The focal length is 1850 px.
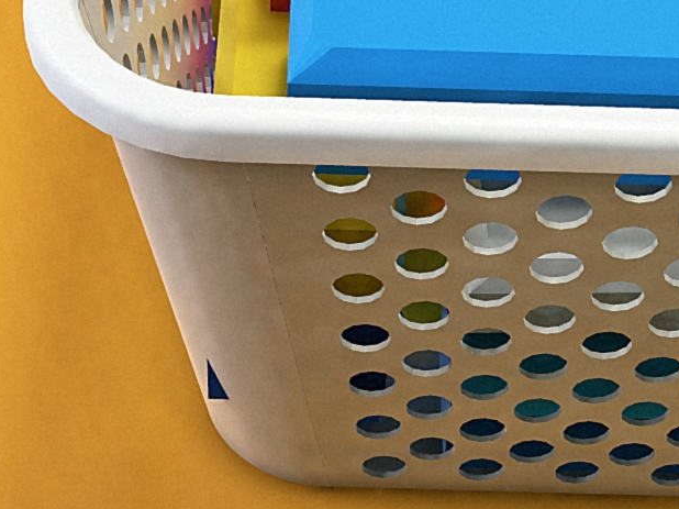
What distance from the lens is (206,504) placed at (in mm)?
348

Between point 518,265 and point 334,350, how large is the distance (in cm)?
3.8

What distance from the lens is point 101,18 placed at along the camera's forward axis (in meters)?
0.291

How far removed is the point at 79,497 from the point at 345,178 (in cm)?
8.7

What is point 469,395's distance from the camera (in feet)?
1.062

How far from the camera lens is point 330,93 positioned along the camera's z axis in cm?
29.5

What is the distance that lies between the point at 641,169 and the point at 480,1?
5.6 centimetres

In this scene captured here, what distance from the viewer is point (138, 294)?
1.263 feet

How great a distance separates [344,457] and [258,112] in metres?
0.104

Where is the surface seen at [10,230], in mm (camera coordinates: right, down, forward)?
(-70, -5, 397)

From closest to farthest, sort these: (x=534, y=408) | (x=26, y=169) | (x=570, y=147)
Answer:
(x=570, y=147), (x=534, y=408), (x=26, y=169)

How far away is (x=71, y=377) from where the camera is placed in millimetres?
369

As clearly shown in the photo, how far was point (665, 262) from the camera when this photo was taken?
28.9cm

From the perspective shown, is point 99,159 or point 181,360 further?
point 99,159

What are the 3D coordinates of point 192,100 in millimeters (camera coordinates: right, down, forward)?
(-20, -21, 257)

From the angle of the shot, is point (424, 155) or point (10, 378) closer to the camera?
point (424, 155)

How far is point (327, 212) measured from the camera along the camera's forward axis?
0.280m

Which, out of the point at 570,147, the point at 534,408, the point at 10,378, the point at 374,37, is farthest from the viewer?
the point at 10,378

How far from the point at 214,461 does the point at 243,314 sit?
5.9cm

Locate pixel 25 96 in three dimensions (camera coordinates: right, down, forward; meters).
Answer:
(-0.072, -0.036, 0.427)

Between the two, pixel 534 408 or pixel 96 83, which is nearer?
pixel 96 83

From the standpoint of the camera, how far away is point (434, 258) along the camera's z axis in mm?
356

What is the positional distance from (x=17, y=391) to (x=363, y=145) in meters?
0.135
